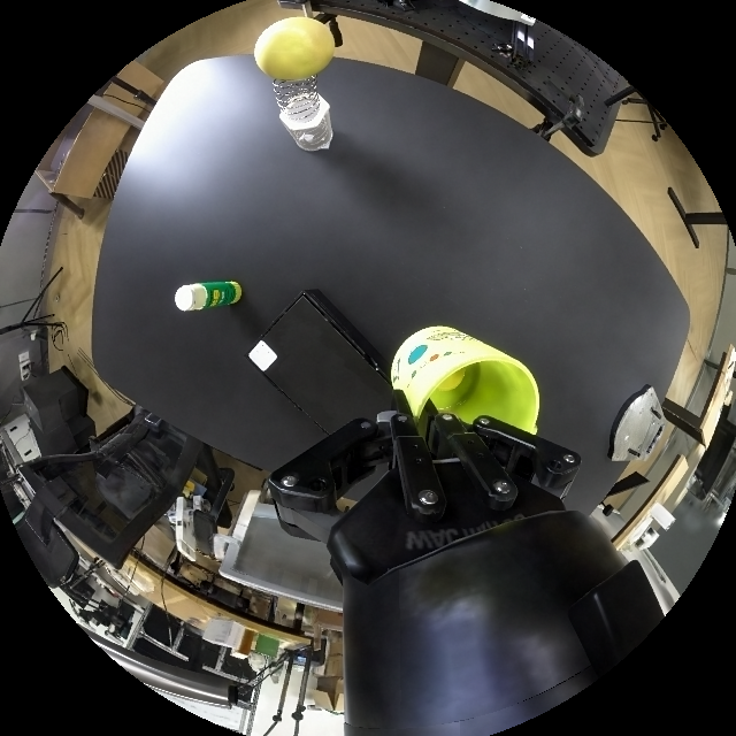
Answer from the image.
the clear cup near [308, 129] depth estimate: 0.206 meters
point [252, 189] depth estimate: 0.280 meters
the black box near [353, 340] depth estimate: 0.268 meters
point [500, 162] depth estimate: 0.261 meters
the silver metal plate near [648, 427] depth estimate: 0.373 meters
point [397, 206] depth estimate: 0.290 meters
depth reading for point [611, 297]: 0.311 meters
